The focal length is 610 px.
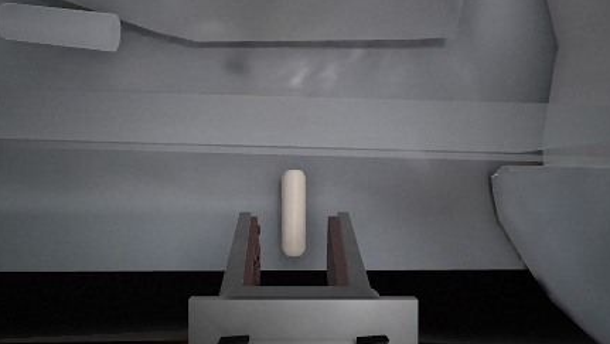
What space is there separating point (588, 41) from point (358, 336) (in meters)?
0.20

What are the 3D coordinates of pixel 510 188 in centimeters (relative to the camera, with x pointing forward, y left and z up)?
(23.7, -7.9, -0.7)

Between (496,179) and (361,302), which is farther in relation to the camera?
(496,179)

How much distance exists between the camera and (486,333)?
0.32 meters

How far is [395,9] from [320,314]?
7.22 inches

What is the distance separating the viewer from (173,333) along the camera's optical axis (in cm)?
34.6

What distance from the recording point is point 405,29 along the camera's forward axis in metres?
0.24

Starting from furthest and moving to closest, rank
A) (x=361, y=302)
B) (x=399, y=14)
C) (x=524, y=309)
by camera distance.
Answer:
(x=524, y=309) → (x=399, y=14) → (x=361, y=302)

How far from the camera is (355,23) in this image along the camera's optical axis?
0.23 m

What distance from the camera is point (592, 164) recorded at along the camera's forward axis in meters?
0.21

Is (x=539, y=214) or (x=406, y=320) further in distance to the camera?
(x=539, y=214)

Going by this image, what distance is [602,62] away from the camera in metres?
0.22

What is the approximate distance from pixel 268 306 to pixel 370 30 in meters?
0.18

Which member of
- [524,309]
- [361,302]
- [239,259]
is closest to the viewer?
[361,302]

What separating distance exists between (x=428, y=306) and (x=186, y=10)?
0.18 meters

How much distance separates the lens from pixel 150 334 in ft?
1.14

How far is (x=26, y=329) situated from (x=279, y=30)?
21.0cm

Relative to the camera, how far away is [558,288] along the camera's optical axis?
232 millimetres

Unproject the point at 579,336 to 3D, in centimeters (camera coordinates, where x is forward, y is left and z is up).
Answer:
(31.6, -14.1, -8.5)

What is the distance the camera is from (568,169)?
0.777ft

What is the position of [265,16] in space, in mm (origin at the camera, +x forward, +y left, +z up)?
(235, 15, 60)
